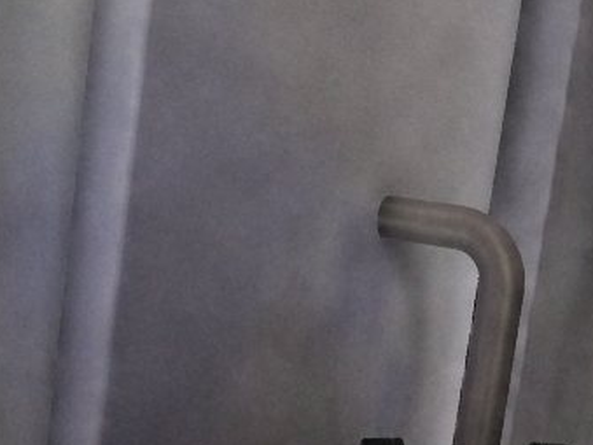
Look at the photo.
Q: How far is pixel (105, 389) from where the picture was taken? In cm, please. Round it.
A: 10 cm from the camera.
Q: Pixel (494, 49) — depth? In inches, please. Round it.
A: 8 in or so.
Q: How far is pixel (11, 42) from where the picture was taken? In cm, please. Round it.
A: Estimated at 9 cm.
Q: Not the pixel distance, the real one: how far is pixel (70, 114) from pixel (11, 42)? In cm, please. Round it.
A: Just about 1 cm.
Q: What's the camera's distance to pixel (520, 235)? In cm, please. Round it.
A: 23 cm.
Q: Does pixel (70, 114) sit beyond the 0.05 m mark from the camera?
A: yes
